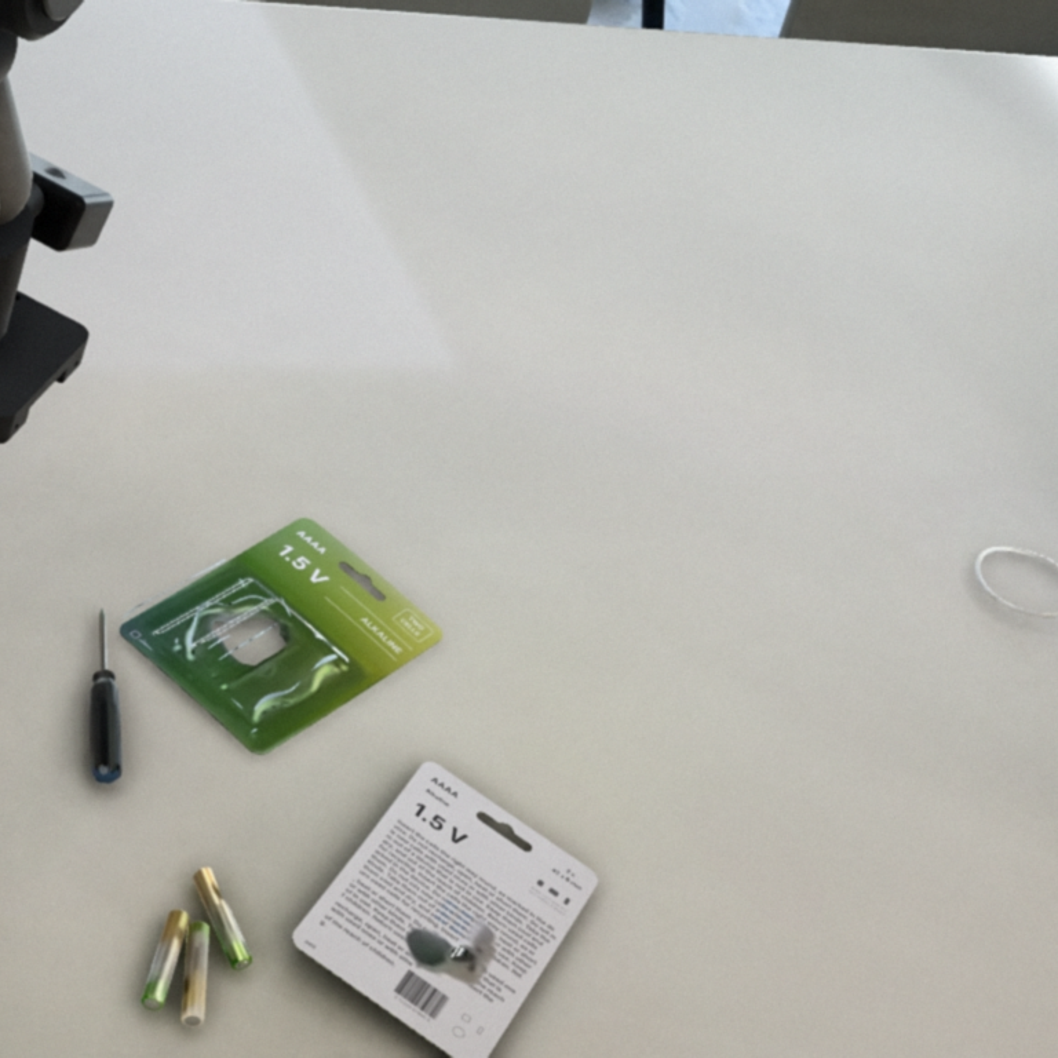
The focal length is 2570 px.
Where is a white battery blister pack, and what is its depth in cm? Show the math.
Pixel: (380, 896)
Edge pixels: (356, 850), (539, 976)
Size in the image = sqrt((539 - 356)**2 + (976 - 850)**2) = 222 px
Physical size ~ 8.1 cm
Distance from the camera = focal length * physical size / size in the image = 2570 * 8.1 / 222 = 93.8 cm
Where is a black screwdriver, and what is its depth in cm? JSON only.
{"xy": [110, 741], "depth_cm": 94.6}
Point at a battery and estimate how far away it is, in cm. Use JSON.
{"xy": [161, 958], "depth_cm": 88.6}
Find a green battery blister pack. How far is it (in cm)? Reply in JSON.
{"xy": [404, 637], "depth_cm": 105.3}
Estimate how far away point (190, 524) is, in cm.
106.3
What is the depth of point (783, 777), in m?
1.069
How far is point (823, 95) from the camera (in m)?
1.515
